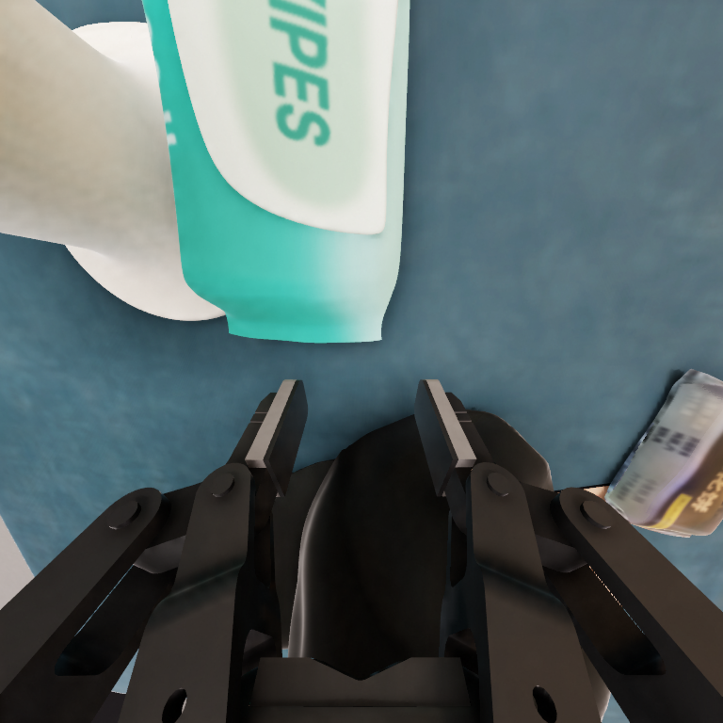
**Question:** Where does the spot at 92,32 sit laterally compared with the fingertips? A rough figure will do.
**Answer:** Left 13 centimeters

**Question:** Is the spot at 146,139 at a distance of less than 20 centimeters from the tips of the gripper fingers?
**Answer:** Yes

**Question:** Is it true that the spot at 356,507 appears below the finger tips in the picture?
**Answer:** Yes

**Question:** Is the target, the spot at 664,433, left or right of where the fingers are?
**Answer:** Right

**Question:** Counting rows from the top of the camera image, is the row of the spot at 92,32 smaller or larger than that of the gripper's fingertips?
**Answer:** Smaller

